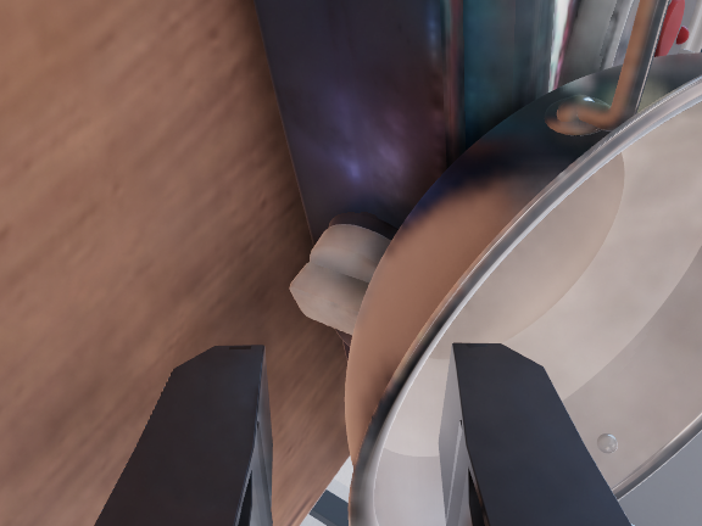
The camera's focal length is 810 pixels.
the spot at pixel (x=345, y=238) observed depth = 14.3 cm.
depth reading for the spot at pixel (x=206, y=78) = 12.5 cm.
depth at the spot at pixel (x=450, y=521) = 10.4 cm.
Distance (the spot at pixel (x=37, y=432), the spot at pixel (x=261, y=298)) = 5.3 cm.
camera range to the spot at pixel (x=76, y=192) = 11.2 cm.
